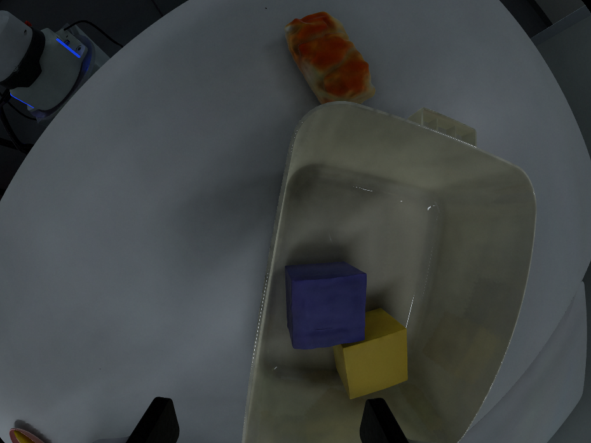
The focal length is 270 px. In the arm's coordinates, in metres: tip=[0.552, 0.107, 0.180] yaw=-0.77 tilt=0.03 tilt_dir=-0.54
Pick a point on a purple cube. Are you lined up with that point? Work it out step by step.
Purple cube: at (311, 307)
Going straight down, the gripper lands at: (268, 298)
Error right in the picture ~ 0.034 m
Error up in the picture ~ 0.007 m (measured in the arm's xy plane; from this camera angle, the point appears below the landing spot)
Picture right, in the arm's axes = (cos(yaw), sin(yaw)) = (cos(-0.77), sin(-0.77)) = (0.718, -0.696)
Picture up, in the arm's axes = (-sin(yaw), cos(yaw)) = (0.696, 0.718)
Move = error right * picture right + error up * picture up = 0.034 * (0.718, -0.696) + 0.007 * (0.696, 0.718) = (0.029, -0.019) m
New position = tip + move = (0.552, 0.107) + (0.029, -0.019) = (0.581, 0.088) m
Length of the move = sqrt(0.029**2 + (-0.019)**2) = 0.035 m
Lined up (within 0.02 m)? 0.035 >= 0.02, so no
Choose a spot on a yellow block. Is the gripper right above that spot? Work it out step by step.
Yellow block: at (374, 356)
Going straight down, the gripper lands at: (268, 298)
Error right in the picture ~ 0.091 m
Error up in the picture ~ -0.042 m
Picture right, in the arm's axes = (cos(yaw), sin(yaw)) = (cos(-0.77), sin(-0.77)) = (0.718, -0.696)
Picture up, in the arm's axes = (-sin(yaw), cos(yaw)) = (0.696, 0.718)
Move = error right * picture right + error up * picture up = 0.091 * (0.718, -0.696) + (-0.042) * (0.696, 0.718) = (0.036, -0.093) m
New position = tip + move = (0.552, 0.107) + (0.036, -0.093) = (0.588, 0.014) m
Length of the move = sqrt(0.036**2 + (-0.093)**2) = 0.100 m
Lined up (within 0.02 m)? 0.100 >= 0.02, so no
